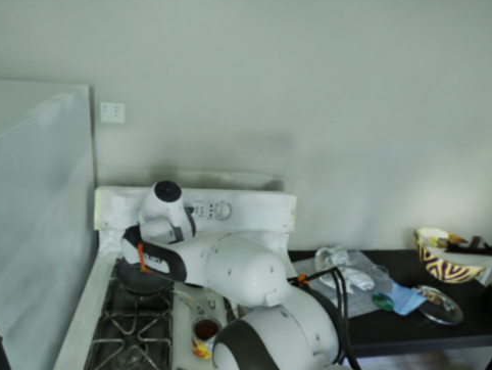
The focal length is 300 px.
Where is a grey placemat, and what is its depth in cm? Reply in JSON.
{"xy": [362, 306], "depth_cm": 125.7}
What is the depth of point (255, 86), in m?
1.229
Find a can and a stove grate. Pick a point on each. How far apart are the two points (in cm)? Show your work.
Can: pixel (201, 347), depth ≈ 81.1 cm
Stove grate: pixel (144, 354), depth ≈ 79.3 cm
Difference across the image ≈ 14.9 cm
Depth difference = 81.1 - 79.3 = 1.8 cm
Distance = √(difference across the image² + depth difference²) = √(14.9² + 1.8²) = 15.0 cm
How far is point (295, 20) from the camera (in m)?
1.155
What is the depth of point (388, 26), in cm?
120.4
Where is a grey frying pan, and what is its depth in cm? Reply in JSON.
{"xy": [143, 283], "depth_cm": 100.2}
